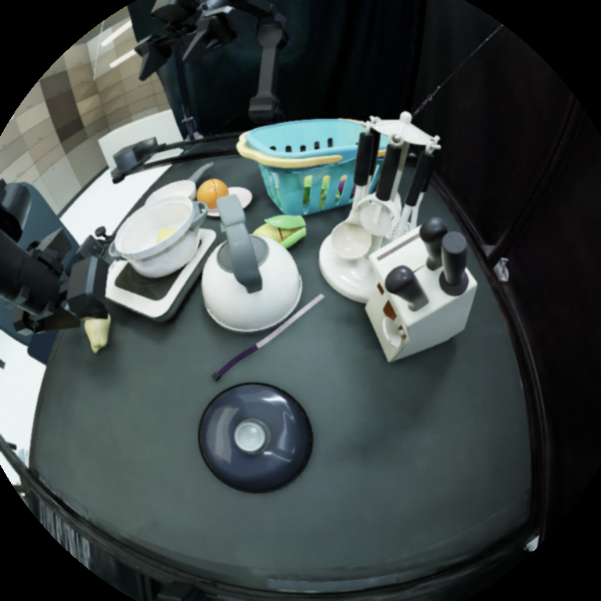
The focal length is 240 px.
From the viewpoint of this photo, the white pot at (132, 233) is 10.6 inches away.
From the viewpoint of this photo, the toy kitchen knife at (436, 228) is 4.4 inches away.
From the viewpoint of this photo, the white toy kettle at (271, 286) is 9.3 inches away.
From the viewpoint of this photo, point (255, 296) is 9.1 inches away.
